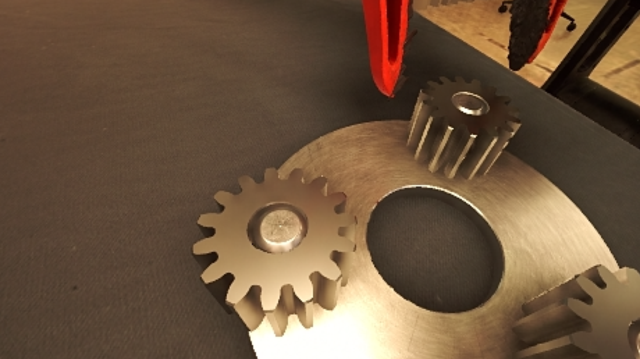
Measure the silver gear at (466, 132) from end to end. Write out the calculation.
Real span ≈ 4.2 cm
Endpoints: (417, 97), (499, 155)
Span in the image = √((499 − 417)² + (155 − 97)²) = 100 px
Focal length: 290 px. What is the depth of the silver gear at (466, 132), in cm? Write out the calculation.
Distance = focal length × real span / span in the image = 290 × 4.2 / 100 = 12.2 cm
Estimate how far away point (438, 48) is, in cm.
22.6
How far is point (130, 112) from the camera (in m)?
0.15
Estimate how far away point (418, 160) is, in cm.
13.1
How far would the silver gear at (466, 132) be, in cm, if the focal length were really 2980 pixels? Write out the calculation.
Distance = focal length × real span / span in the image = 2980 × 4.2 / 100 = 125.2 cm
